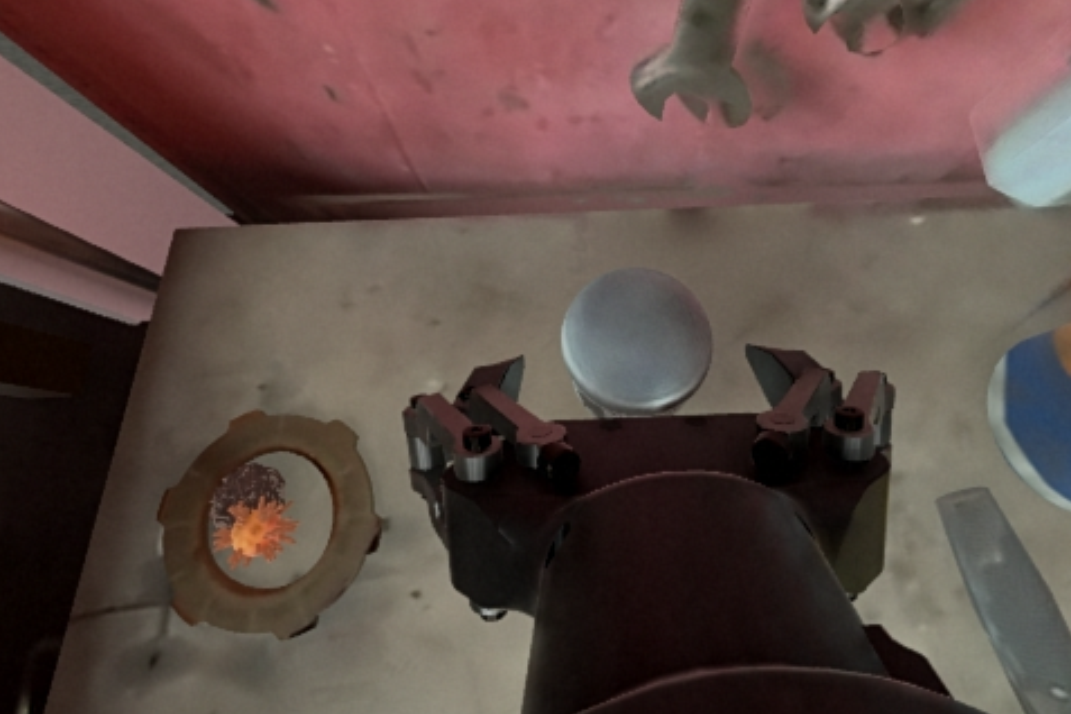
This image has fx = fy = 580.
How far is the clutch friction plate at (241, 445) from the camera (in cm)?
26.6
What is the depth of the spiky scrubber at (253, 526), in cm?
26.2
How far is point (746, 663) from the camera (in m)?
0.056
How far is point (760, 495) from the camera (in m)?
0.091
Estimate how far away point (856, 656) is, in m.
0.062
